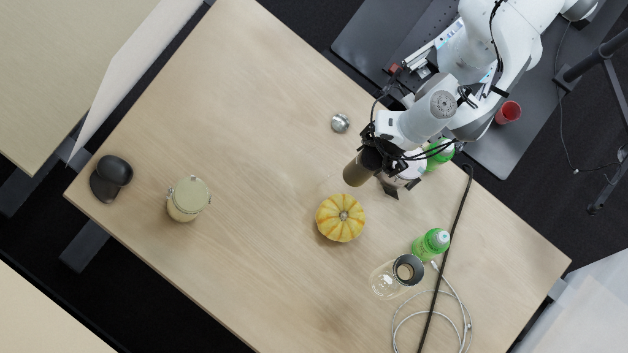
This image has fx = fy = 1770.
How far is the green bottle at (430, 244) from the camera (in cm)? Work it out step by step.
True size ≈ 6.3 cm
Edge pixels: (424, 234), (436, 255)
Size in the image = √((436 − 424)² + (255 − 234)²) = 24 px
Depth = focal length × true size / size in the image = 1770 × 6.3 / 24 = 464.6 cm
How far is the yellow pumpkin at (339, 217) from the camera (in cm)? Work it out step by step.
True size ≈ 12.7 cm
Edge pixels: (323, 201), (358, 235)
Size in the image = √((358 − 323)² + (235 − 201)²) = 49 px
Depth = focal length × true size / size in the image = 1770 × 12.7 / 49 = 458.8 cm
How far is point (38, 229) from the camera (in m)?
5.288
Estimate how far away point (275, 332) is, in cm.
454.5
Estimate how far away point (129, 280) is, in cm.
531.7
